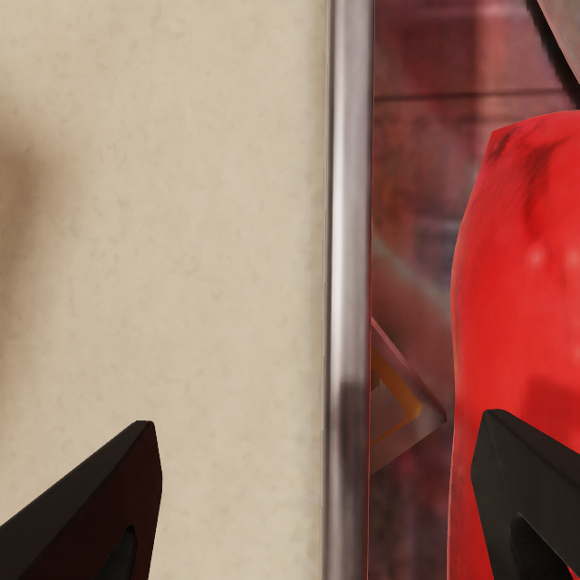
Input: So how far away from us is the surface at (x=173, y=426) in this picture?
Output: Approximately 0.183 meters.
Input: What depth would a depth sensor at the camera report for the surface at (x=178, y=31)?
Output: Approximately 0.183 meters.
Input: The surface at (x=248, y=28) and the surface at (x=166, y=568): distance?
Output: Approximately 0.191 meters.
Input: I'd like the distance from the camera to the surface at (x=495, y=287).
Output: Approximately 0.149 meters.
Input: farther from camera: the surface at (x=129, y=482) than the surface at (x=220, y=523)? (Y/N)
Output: N.
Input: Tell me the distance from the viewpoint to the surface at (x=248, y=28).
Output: Approximately 0.179 meters.
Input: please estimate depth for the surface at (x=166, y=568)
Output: Approximately 0.184 meters.
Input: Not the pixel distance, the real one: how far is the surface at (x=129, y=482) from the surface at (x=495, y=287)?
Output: Approximately 0.117 meters.
